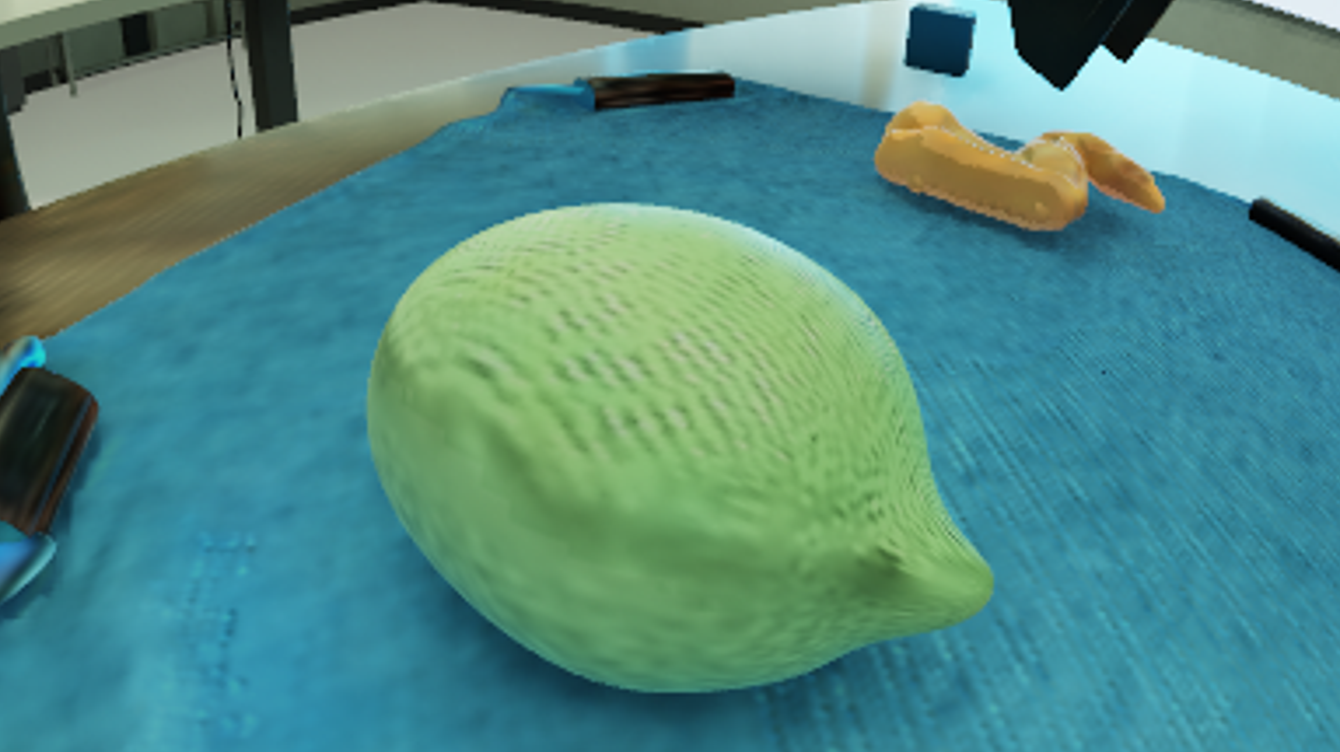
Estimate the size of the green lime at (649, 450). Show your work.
Actual size: about 4.3 cm
Edges: (407, 531), (905, 365)
Size in the image = sqrt((905 - 407)^2 + (531 - 365)^2) = 525 px
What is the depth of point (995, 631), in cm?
8.2
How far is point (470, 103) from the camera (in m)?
0.27
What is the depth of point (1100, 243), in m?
0.18
